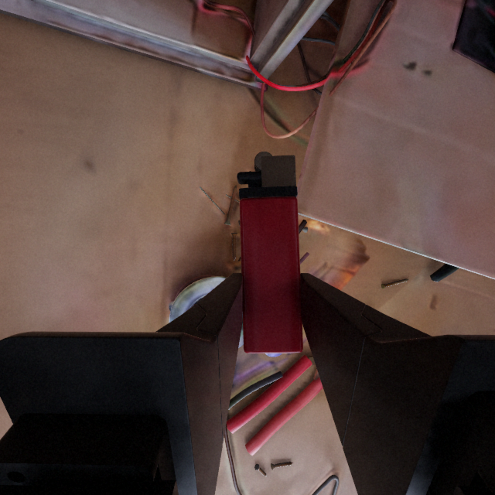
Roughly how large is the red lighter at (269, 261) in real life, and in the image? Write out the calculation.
Real span ≈ 8.0 cm
Endpoints: (266, 151), (273, 353)
Apparent span = √((273 − 266)² + (353 − 151)²) = 202 px
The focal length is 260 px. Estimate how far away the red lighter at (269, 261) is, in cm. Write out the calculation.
Distance from the camera = focal length × real span ÷ apparent span = 260 × 8.0 ÷ 202 = 10.3 cm
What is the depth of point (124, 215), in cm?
21.4
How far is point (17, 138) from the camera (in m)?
0.186
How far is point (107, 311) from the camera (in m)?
0.222
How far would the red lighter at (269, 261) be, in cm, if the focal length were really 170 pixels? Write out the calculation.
Distance from the camera = focal length × real span ÷ apparent span = 170 × 8.0 ÷ 202 = 6.7 cm
